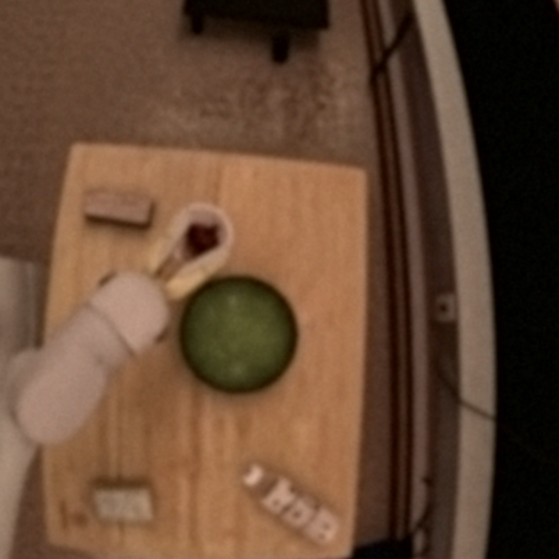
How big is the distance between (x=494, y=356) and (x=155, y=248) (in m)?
0.79

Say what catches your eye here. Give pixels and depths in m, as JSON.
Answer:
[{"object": "small kitchen sponge", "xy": [128, 499], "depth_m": 0.685}, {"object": "green bowl", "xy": [242, 351], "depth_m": 0.773}, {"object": "white plastic bottle", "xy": [285, 499], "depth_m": 0.697}]

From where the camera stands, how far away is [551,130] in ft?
2.38

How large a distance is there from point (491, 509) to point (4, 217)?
158.3 centimetres

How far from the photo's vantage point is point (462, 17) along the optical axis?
3.244 ft

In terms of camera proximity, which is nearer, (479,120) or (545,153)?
(545,153)

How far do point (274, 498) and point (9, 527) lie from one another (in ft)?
1.49

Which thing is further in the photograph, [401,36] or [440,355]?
[401,36]

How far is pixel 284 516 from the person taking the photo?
2.299 feet

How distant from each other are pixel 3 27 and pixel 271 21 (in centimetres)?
104.8

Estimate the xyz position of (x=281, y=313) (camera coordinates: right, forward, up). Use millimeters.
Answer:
(4, 770, -61)

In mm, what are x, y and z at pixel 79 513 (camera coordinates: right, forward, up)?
(-383, 690, -457)

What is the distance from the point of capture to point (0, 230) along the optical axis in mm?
1148

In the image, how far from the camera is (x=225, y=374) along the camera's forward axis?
0.75 metres

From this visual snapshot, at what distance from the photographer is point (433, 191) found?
3.279 feet

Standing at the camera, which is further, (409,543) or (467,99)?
(409,543)

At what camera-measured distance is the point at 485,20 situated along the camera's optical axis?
885 millimetres

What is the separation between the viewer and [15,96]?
119.9cm
